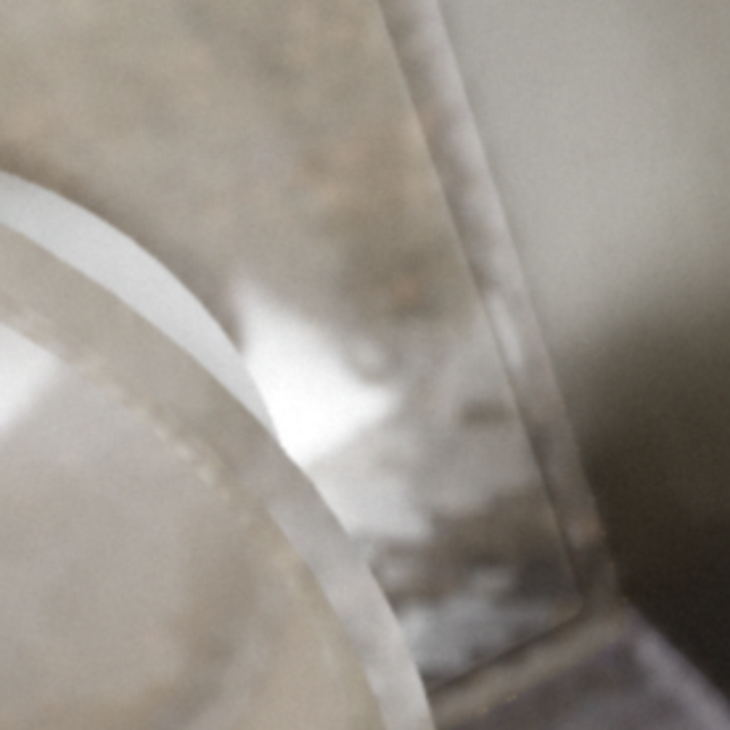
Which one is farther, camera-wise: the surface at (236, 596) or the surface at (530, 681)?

the surface at (530, 681)

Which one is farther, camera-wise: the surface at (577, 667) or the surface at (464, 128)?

the surface at (577, 667)

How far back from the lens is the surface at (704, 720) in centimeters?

25.9cm

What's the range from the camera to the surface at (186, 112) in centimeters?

23.5cm

